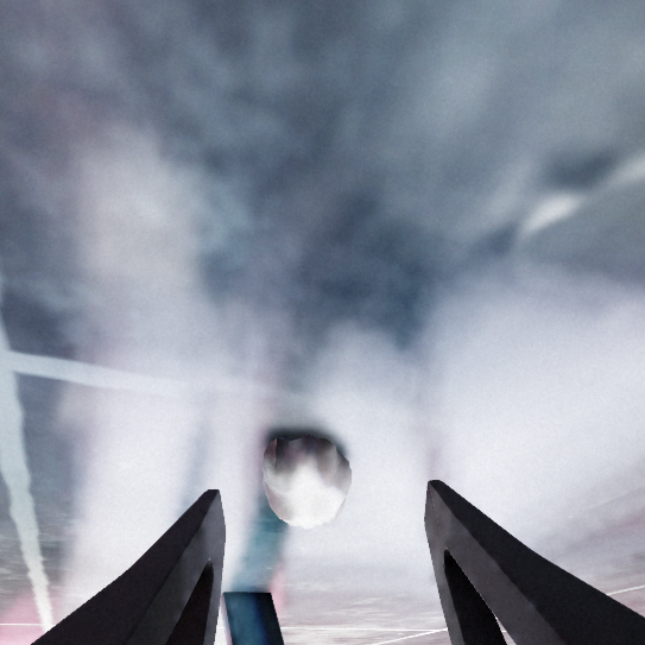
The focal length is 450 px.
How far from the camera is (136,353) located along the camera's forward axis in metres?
0.09

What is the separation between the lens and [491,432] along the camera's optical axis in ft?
0.42

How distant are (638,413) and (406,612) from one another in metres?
0.34

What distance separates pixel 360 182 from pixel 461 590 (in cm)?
8.0

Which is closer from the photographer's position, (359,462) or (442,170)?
(442,170)

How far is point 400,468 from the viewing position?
143 mm

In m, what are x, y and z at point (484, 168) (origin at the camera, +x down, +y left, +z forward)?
(-0.021, -0.023, 0.065)

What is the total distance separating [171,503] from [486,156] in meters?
0.15

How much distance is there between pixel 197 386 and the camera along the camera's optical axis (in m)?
0.10

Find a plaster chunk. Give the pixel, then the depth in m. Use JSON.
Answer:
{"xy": [310, 473], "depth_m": 0.120}

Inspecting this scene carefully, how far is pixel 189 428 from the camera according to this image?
11.6 cm

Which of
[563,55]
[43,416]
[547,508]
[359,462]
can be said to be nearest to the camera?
[563,55]

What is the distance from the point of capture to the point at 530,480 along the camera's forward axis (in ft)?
0.51

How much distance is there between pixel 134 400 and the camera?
0.10 metres

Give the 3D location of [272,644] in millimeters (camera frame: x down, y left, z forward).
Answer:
(200, 31, 267)

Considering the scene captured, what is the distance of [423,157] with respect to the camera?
0.06 m

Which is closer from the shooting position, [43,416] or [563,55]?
[563,55]

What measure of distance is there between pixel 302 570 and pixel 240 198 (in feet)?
0.79
